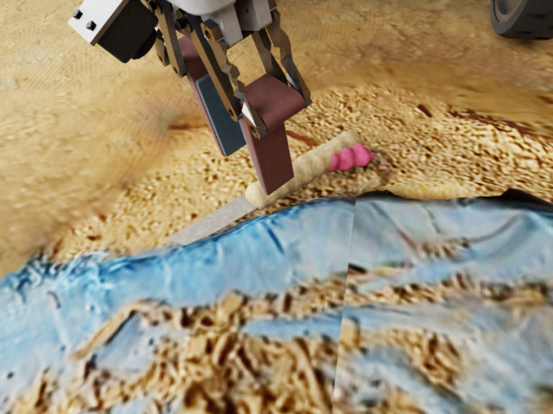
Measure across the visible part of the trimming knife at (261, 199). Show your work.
Actual size ≈ 14.7 cm
Edge pixels: (182, 244), (363, 143)
Apparent size = √((363 − 182)² + (244 − 143)²) = 207 px
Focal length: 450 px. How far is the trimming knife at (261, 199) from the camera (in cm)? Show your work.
Distance from the camera = focal length × actual size / apparent size = 450 × 14.7 / 207 = 32.0 cm
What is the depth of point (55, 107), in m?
0.381
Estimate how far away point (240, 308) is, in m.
0.260
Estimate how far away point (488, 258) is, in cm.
26.3
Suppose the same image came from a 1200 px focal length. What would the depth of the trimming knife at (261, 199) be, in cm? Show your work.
Distance from the camera = focal length × actual size / apparent size = 1200 × 14.7 / 207 = 85.2 cm
